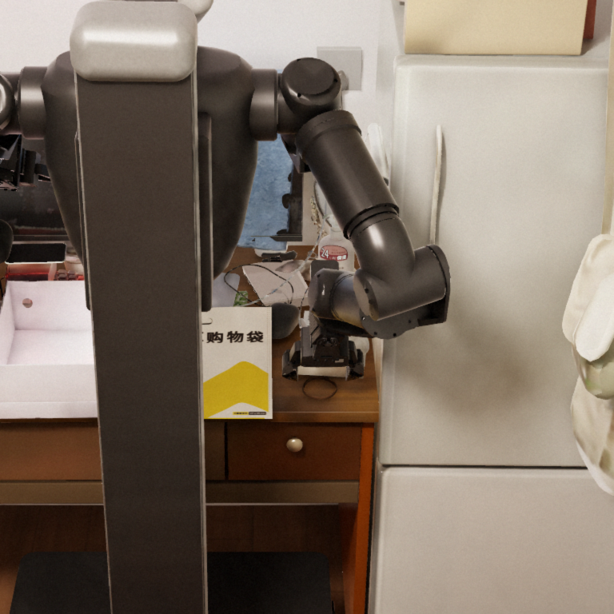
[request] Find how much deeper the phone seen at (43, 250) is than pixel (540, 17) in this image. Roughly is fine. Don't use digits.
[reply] Two feet.
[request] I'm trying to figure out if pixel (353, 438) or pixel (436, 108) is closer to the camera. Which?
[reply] Pixel (436, 108).
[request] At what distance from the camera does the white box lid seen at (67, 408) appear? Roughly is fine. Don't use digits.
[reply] Eight feet.
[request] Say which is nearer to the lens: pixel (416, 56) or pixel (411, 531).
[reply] Pixel (416, 56).
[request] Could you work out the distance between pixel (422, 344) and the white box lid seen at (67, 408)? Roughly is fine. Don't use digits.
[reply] Two feet.
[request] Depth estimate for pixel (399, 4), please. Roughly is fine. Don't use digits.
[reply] Eight feet.
